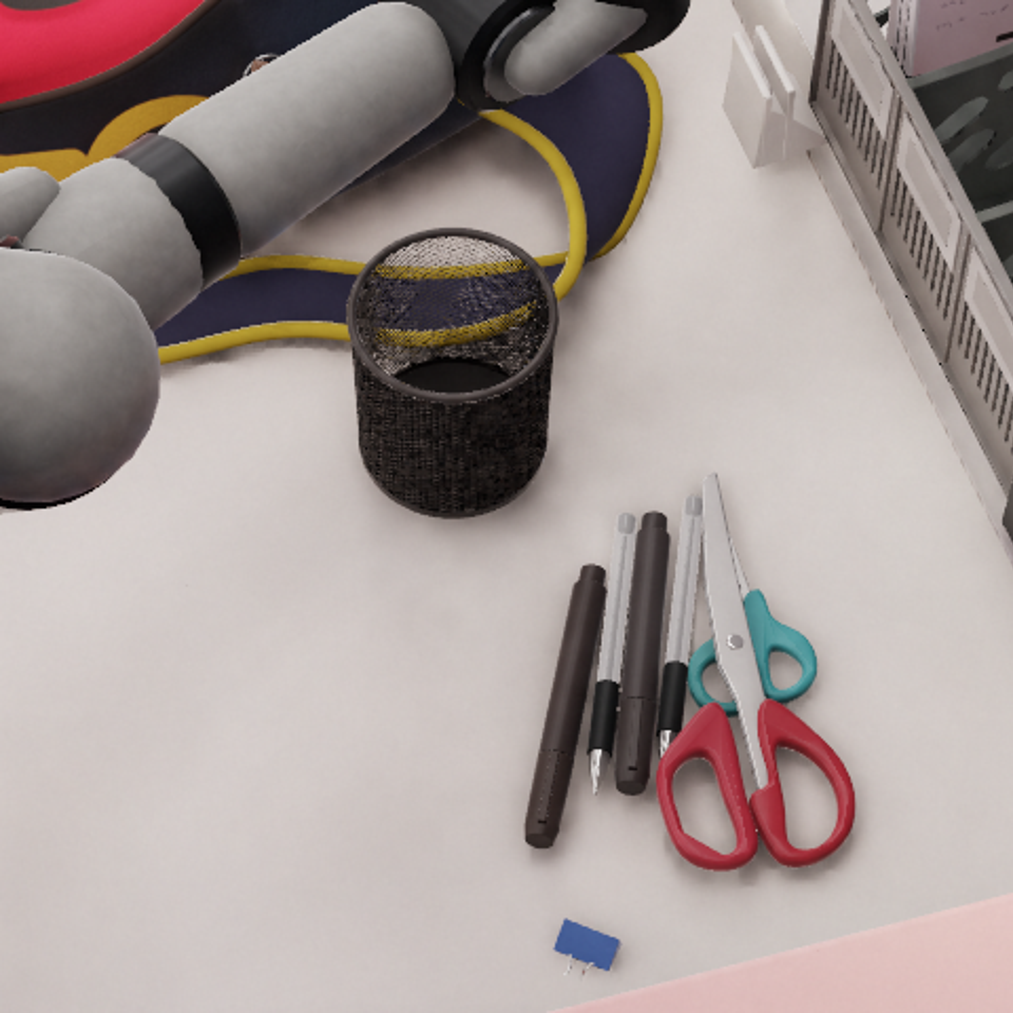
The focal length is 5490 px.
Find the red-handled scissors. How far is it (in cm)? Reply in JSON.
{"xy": [746, 680], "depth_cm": 233.0}
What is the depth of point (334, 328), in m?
2.42
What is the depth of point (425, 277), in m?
2.45
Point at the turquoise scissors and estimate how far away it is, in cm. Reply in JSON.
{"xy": [765, 642], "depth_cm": 234.6}
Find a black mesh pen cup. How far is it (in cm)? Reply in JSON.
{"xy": [423, 414], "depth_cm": 231.4}
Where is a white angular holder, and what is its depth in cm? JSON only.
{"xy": [758, 79], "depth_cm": 245.3}
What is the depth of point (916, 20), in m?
2.39
